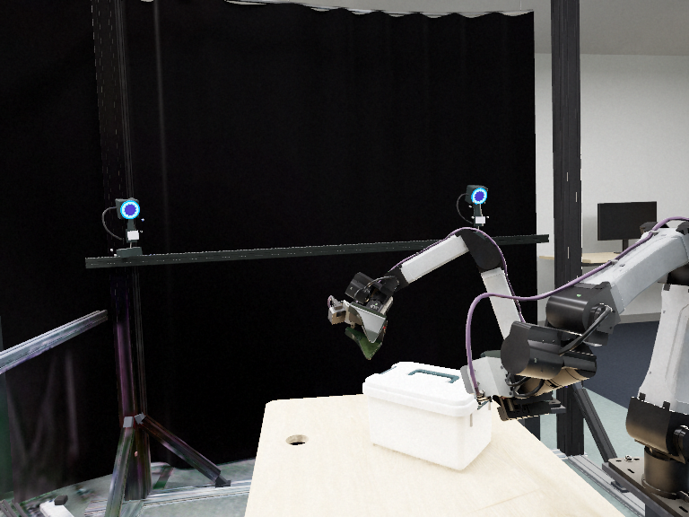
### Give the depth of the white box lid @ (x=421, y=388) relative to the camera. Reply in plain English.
Somewhere near 0.92 m.

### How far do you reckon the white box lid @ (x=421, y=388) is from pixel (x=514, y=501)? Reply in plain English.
It comes to 0.25 m.

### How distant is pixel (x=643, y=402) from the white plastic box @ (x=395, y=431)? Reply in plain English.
0.45 m

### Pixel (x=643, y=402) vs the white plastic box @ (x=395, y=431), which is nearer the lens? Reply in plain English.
Pixel (x=643, y=402).

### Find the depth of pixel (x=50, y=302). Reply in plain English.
About 1.96 m from the camera.

